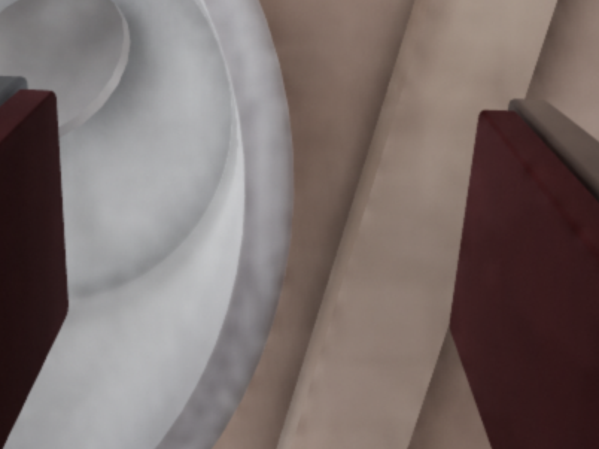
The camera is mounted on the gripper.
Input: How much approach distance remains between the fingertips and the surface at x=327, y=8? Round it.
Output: approximately 0.09 m
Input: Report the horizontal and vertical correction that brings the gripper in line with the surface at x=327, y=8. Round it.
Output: 0.01 m to the right and 0.00 m up
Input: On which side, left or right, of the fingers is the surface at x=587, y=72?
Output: right
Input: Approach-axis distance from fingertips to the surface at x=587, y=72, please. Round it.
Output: approximately 0.08 m
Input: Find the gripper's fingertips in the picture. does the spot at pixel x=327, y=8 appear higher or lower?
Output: higher
